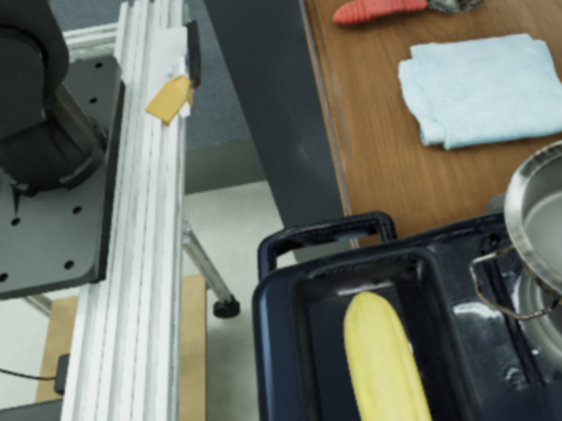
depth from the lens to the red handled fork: 46.5 cm
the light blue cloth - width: 11.3 cm
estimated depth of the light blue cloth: 39.6 cm
